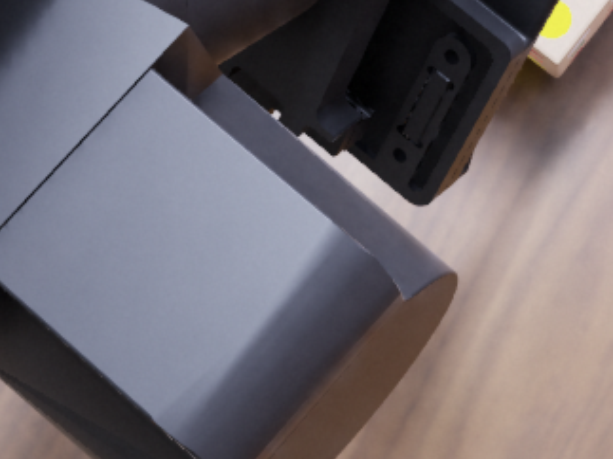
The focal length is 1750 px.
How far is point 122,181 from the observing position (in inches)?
9.26

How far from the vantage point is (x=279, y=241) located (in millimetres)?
231

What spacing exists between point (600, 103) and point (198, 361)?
1.069ft

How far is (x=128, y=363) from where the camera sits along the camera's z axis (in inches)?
9.03

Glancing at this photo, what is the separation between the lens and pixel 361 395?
0.271 m

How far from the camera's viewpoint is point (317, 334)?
23.1cm

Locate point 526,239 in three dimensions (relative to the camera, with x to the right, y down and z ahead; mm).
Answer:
(66, 3, 526)

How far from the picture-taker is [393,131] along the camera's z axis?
1.208 feet

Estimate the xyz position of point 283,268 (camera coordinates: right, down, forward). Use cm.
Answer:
(-0.3, 0.5, 23.0)

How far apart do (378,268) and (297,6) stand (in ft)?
0.360

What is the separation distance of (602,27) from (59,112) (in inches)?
12.87

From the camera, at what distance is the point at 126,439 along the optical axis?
254mm

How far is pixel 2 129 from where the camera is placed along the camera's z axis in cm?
23.7

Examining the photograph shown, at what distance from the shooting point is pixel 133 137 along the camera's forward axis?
0.236 m

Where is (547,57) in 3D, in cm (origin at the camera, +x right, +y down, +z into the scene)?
(6.6, -4.7, 47.8)
